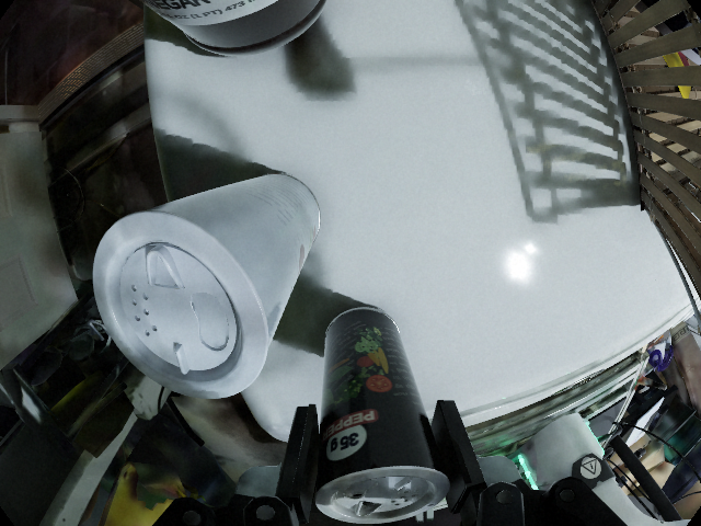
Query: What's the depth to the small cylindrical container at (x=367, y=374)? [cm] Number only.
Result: 9.8
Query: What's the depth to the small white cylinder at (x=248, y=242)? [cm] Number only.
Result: 5.0
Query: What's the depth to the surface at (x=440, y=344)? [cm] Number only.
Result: 15.9
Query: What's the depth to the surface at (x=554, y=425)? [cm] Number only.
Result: 33.7
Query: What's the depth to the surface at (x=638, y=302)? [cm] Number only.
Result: 16.2
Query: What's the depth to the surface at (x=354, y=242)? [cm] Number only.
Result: 13.7
